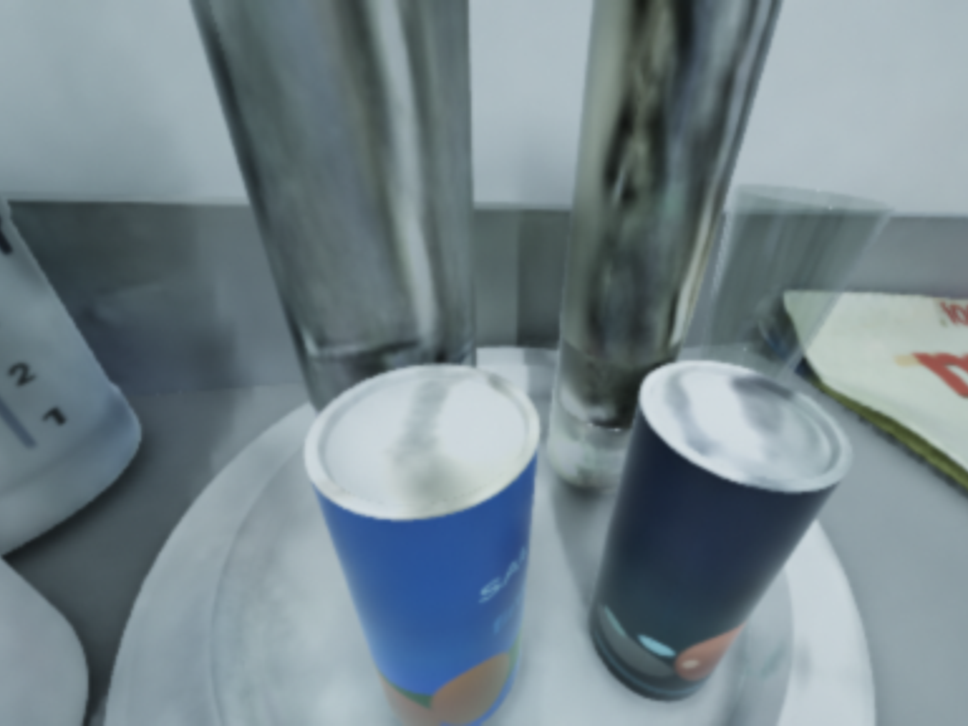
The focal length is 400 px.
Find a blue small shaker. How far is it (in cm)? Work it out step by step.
Pixel: (414, 449)
Endpoints: (332, 544), (528, 544)
Size in pixels = 528 − 332 = 196 px
True size ≈ 3.6 cm
Distance from the camera = focal length × true size / size in pixels = 400 × 3.6 / 196 = 7.3 cm
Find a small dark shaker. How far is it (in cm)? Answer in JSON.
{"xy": [749, 490], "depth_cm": 6.7}
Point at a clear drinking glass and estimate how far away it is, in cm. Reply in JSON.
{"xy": [785, 258], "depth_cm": 19.9}
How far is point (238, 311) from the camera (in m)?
0.204
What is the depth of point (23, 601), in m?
0.100
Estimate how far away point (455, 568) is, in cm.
6.6
